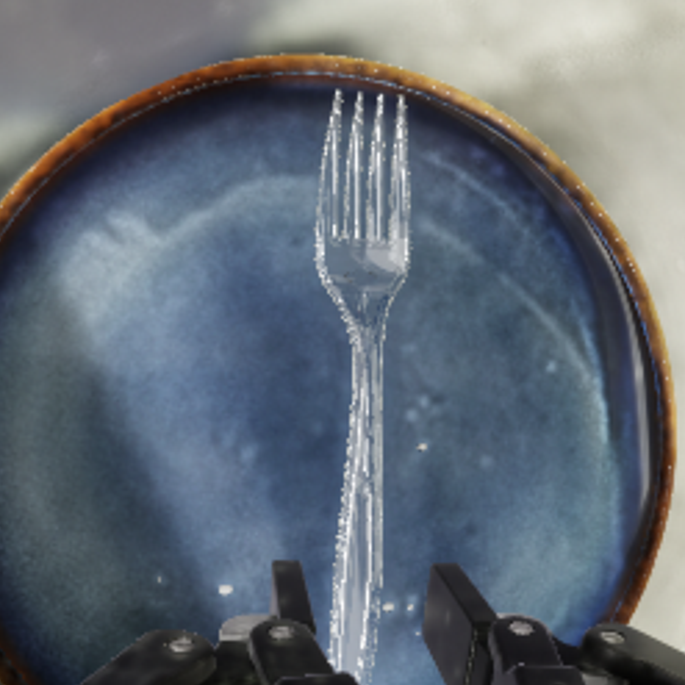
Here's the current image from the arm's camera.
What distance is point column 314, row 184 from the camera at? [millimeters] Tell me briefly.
190 millimeters, roughly.
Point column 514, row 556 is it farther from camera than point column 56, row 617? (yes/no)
Yes.
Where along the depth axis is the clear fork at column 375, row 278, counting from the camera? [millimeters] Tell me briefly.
189 millimeters, roughly.
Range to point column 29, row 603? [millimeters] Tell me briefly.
Approximately 161 millimeters.
